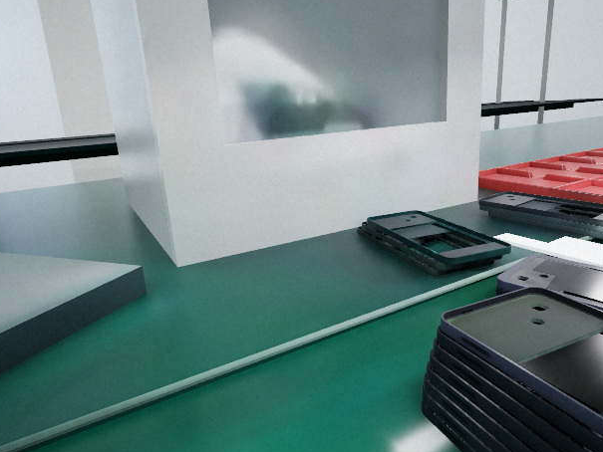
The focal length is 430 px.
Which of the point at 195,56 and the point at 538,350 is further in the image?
the point at 195,56

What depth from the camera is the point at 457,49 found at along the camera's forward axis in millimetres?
599

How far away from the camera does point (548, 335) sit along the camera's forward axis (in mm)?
213

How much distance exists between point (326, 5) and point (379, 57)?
0.316 feet

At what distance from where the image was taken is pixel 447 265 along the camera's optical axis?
1.309 feet

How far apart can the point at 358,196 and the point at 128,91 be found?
0.325 m

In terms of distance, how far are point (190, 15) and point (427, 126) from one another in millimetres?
340

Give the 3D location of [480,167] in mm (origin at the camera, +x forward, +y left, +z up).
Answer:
(967, -402, 131)

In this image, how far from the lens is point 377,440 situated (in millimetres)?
224

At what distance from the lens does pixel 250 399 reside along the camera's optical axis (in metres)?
0.262

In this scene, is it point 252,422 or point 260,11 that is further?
point 260,11

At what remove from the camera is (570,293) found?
0.323 m

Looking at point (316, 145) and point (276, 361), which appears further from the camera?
point (316, 145)

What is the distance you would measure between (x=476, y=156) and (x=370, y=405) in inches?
20.24

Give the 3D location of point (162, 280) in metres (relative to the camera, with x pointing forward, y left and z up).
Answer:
(0.439, 0.141, -0.055)

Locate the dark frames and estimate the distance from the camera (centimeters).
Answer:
(518, 198), 60.4 centimeters

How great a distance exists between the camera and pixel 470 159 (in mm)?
655

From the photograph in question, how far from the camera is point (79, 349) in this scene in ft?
1.047
